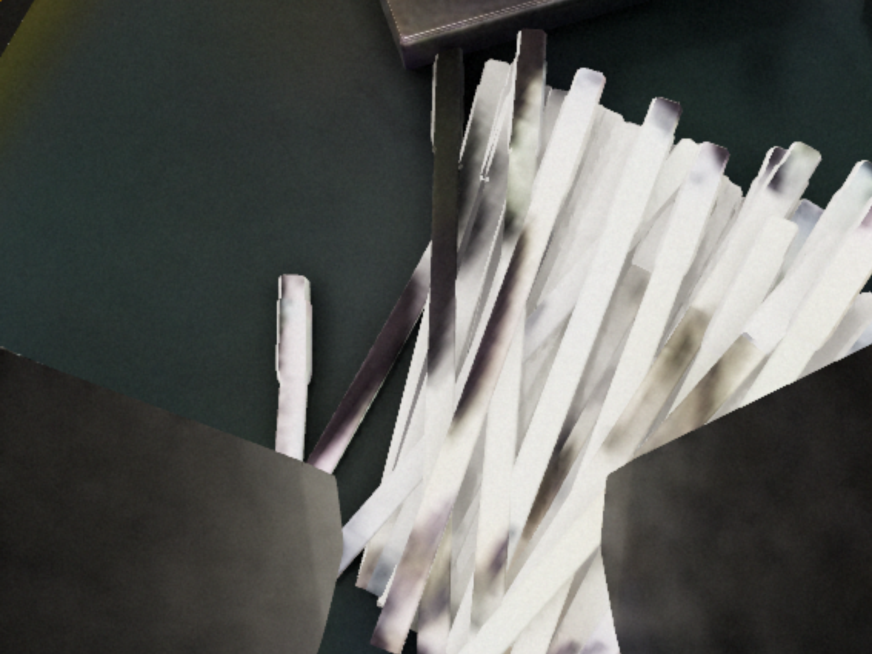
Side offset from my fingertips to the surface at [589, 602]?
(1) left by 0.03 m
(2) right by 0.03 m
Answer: 2
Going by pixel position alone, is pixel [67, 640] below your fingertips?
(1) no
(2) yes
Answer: 2
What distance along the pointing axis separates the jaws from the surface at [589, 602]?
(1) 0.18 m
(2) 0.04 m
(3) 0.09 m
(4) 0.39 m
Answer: 3
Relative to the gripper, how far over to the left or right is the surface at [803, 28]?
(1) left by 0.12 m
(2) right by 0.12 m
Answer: 2
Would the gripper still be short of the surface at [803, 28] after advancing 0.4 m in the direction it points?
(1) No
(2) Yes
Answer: 1
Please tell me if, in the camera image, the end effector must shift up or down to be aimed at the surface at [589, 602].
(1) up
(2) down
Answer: 2
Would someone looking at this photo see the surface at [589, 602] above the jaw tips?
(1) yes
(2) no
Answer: 2
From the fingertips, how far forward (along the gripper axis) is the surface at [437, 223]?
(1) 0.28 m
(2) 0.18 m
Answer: 2
